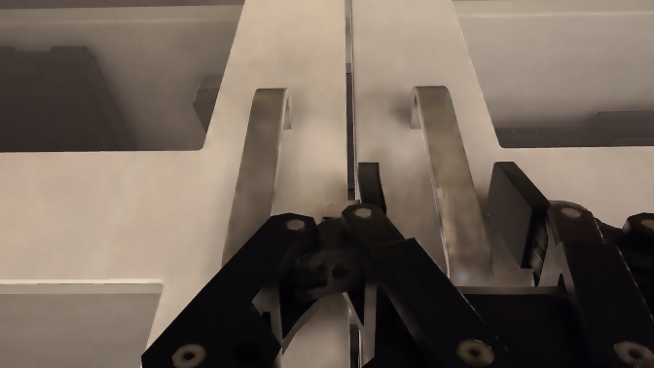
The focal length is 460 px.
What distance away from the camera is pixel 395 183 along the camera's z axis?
0.186 meters

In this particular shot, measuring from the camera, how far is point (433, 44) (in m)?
0.252

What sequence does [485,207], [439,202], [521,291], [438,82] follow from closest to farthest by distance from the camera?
[521,291] → [439,202] → [485,207] → [438,82]

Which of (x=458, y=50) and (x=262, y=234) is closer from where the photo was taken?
(x=262, y=234)

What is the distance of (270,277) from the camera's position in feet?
0.331

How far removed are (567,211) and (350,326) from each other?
0.113 meters

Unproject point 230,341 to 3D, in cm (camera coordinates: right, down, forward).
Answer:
(-1.7, 2.8, 8.3)

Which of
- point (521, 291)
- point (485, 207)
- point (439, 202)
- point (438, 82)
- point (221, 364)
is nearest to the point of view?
point (221, 364)

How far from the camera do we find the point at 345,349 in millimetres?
140

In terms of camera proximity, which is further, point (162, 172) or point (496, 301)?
point (162, 172)

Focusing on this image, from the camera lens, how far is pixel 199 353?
0.080 meters

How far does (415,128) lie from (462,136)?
0.070ft

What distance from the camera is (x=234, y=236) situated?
5.52 inches

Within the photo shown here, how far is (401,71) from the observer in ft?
0.776

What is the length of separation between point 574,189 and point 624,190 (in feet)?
0.063

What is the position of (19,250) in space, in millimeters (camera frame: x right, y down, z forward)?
(-111, 24, 168)

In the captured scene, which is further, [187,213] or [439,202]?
[187,213]

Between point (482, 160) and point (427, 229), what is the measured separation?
4.5cm

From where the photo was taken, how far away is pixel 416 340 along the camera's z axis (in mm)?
83

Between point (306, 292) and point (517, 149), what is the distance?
122 mm

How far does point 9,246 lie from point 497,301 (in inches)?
6.63

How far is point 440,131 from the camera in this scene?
0.168 metres

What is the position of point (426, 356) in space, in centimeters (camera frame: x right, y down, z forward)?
(1.7, 3.0, 7.9)
